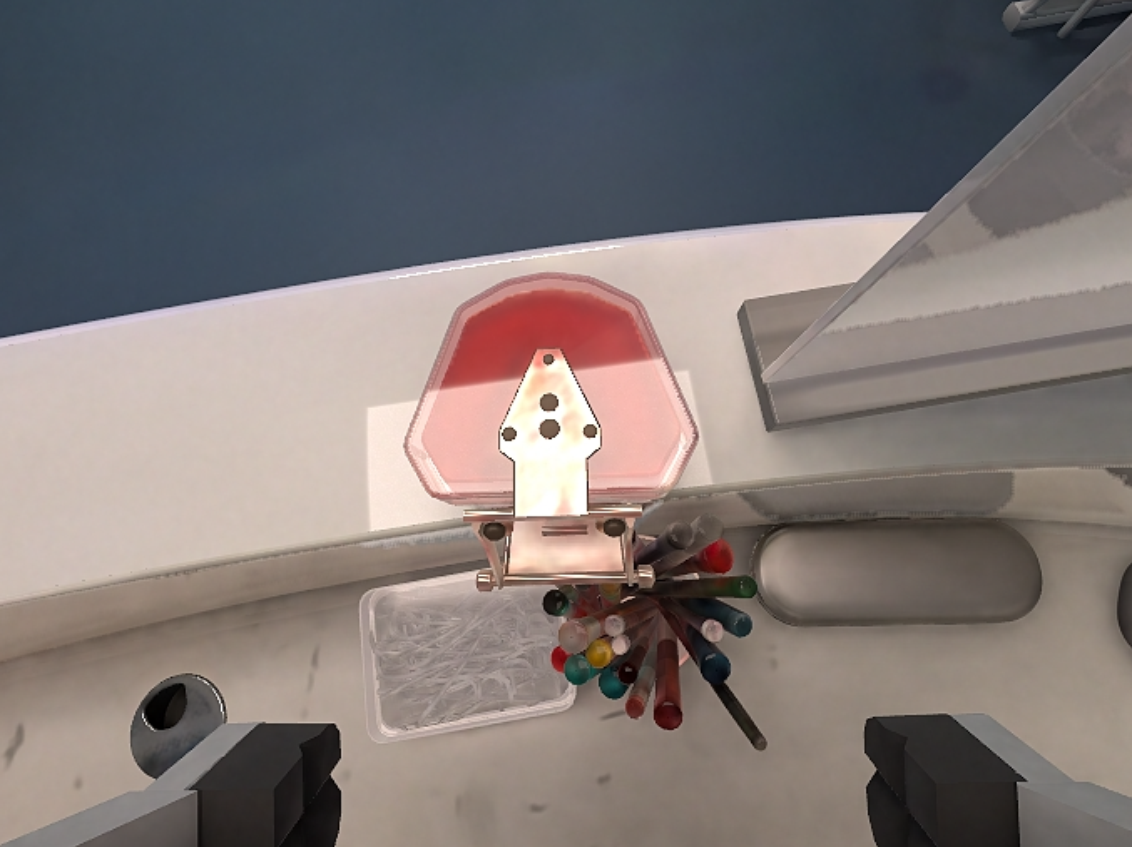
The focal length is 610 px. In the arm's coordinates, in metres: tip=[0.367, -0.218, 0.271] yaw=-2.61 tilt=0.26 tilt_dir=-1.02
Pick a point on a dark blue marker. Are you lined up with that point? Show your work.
Dark blue marker: pixel (709, 664)
Spot straight below the gripper: (601, 632)
Gap right in the picture ≈ 0.045 m
Gap up in the picture ≈ -0.012 m
Picture right, in the arm's axes = (cos(yaw), sin(yaw)) = (cos(-2.61), sin(-2.61)) = (-0.862, -0.507)
Picture up, in the arm's axes = (-sin(yaw), cos(yaw)) = (0.507, -0.862)
Move = gap right × picture right + gap up × picture up = 0.045 × (-0.862, -0.507) + (-0.012) × (0.507, -0.862) = (-0.045, -0.012) m
New position = tip + move = (0.367, -0.218) + (-0.045, -0.012) = (0.322, -0.230) m
Length of the move = √((-0.045)² + (-0.012)²) = 0.047 m
Lined up (within 0.02 m)? 0.047 ≥ 0.02, so no
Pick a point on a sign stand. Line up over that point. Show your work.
Sign stand: pixel (980, 301)
Spot straight below the gripper: (601, 632)
Gap right in the picture ≈ 0.102 m
Gap up in the picture ≈ 0.090 m
Picture right, in the arm's axes = (cos(yaw), sin(yaw)) = (cos(-2.61), sin(-2.61)) = (-0.862, -0.507)
Picture up, in the arm's axes = (-sin(yaw), cos(yaw)) = (0.507, -0.862)
Move = gap right × picture right + gap up × picture up = 0.102 × (-0.862, -0.507) + 0.090 × (0.507, -0.862) = (-0.042, -0.129) m
New position = tip + move = (0.367, -0.218) + (-0.042, -0.129) = (0.325, -0.347) m
Length of the move = √((-0.042)² + (-0.129)²) = 0.136 m
Lined up before moving (within 0.02 m)? 0.136 ≥ 0.02, so no
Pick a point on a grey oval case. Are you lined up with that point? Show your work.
Grey oval case: pixel (922, 575)
Spot straight below the gripper: (601, 632)
Gap right in the picture ≈ 0.196 m
Gap up in the picture ≈ 0.018 m
Picture right, in the arm's axes = (cos(yaw), sin(yaw)) = (cos(-2.61), sin(-2.61)) = (-0.862, -0.507)
Picture up, in the arm's axes = (-sin(yaw), cos(yaw)) = (0.507, -0.862)
Move = gap right × picture right + gap up × picture up = 0.196 × (-0.862, -0.507) + 0.018 × (0.507, -0.862) = (-0.160, -0.115) m
New position = tip + move = (0.367, -0.218) + (-0.160, -0.115) = (0.207, -0.333) m
Length of the move = √((-0.160)² + (-0.115)²) = 0.197 m
Lined up (within 0.02 m)? 0.197 ≥ 0.02, so no
